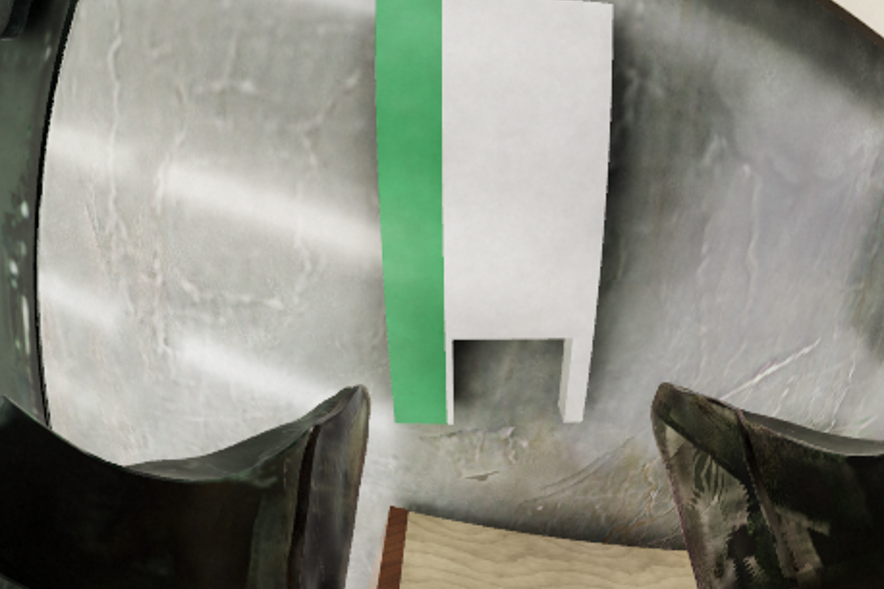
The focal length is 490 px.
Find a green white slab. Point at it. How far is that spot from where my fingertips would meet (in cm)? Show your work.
Where the fingertips would meet: at (518, 376), depth ≈ 13.1 cm
Green white slab: at (493, 178), depth ≈ 14.0 cm
Forward = object depth - fingertip depth = 14.0 - 13.1 = 0.9 cm
Right of the fingertips ≈ -0.6 cm
Down from the fingertips ≈ -5.6 cm
Straight-line distance = sqrt(forward^2 + right^2 + down^2) = sqrt(0.9^2 + (-0.6)^2 + (-5.6)^2) = 5.7 cm
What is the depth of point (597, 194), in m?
0.142
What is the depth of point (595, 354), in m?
0.177
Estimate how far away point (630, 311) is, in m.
0.171
